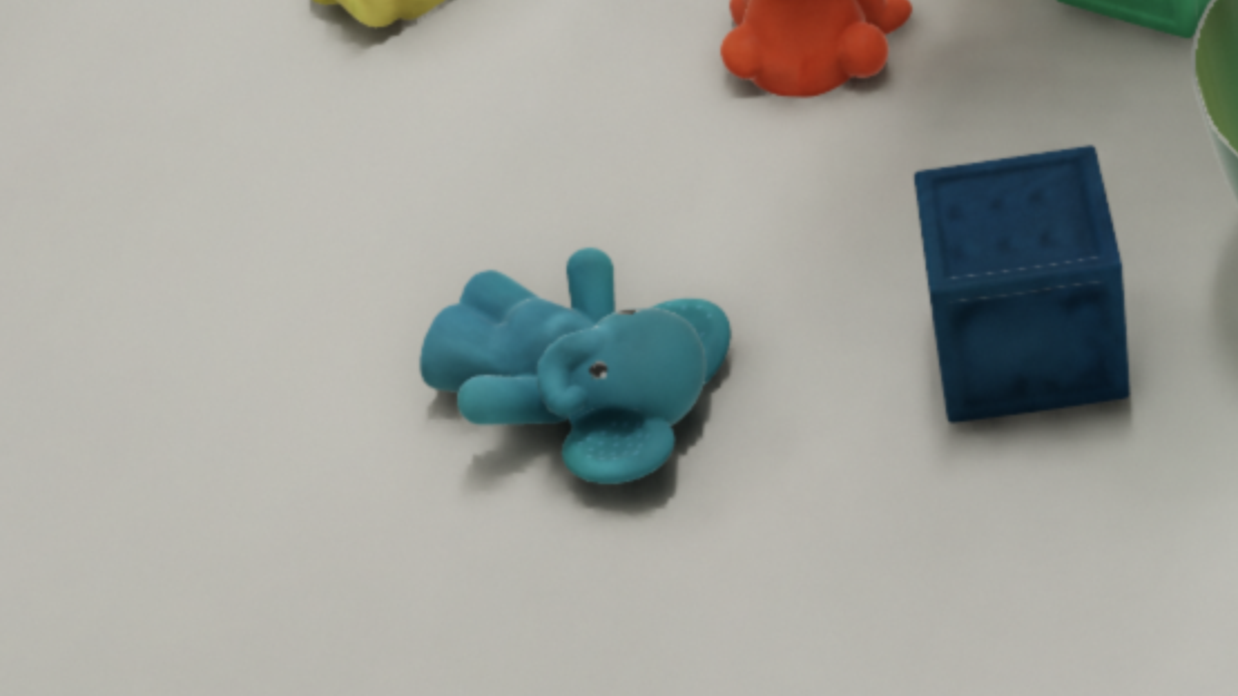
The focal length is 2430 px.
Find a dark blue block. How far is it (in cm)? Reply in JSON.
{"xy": [998, 284], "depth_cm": 68.1}
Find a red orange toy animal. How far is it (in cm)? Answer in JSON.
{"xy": [810, 47], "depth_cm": 83.0}
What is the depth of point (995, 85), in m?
0.829
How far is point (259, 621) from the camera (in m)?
0.696
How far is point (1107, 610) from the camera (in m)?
0.663
